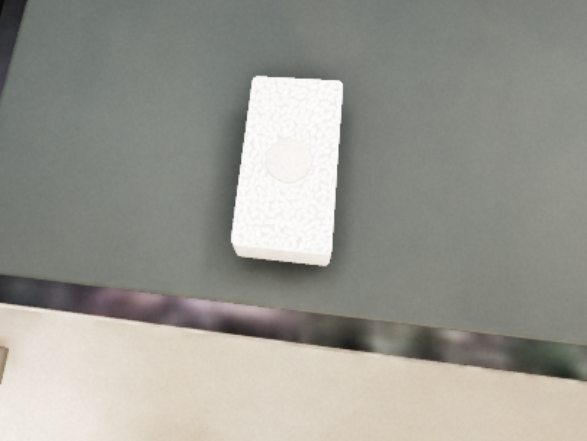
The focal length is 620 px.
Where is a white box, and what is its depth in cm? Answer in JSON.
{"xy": [281, 124], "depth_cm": 24.0}
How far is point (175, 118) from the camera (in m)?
0.271
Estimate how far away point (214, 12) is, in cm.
28.5
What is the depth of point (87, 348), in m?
1.007
